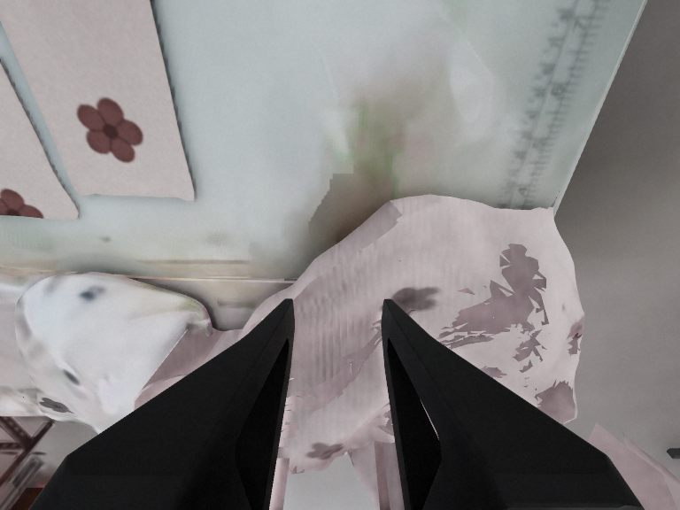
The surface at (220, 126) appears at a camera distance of 155 mm.
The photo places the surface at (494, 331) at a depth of 160 mm.
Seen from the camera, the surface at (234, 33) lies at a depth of 134 mm.
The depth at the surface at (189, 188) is 167 mm.
